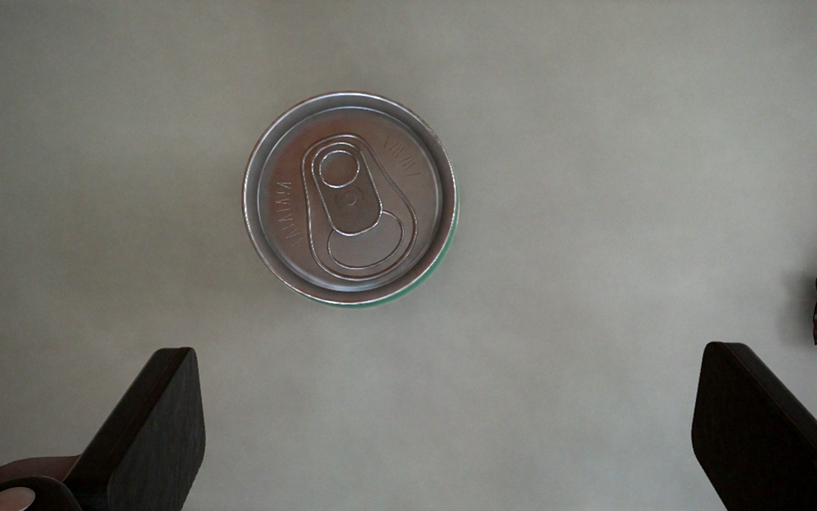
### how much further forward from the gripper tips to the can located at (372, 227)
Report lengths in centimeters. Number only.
5

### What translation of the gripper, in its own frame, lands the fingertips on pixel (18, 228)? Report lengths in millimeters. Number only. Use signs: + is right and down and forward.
[-160, 22, 148]

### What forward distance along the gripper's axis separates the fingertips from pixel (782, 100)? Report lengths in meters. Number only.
0.17

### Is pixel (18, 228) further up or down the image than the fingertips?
up

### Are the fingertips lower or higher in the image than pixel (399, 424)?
higher

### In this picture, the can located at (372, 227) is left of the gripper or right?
left

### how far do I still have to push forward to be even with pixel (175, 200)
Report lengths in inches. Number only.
6

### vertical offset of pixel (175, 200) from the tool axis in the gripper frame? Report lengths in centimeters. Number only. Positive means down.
1

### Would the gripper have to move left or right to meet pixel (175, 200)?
left

